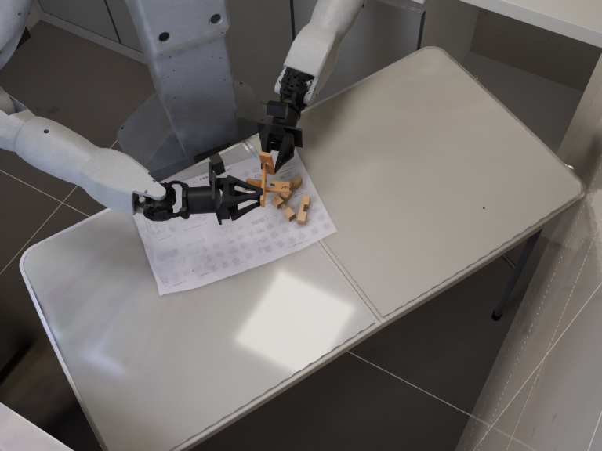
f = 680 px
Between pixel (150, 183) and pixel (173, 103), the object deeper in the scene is pixel (173, 103).
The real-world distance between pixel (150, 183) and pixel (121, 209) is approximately 0.1 m.
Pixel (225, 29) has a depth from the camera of 1.5 m.
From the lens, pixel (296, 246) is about 1.5 m away.
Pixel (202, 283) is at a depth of 1.5 m.
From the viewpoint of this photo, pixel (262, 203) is 1.4 m away.
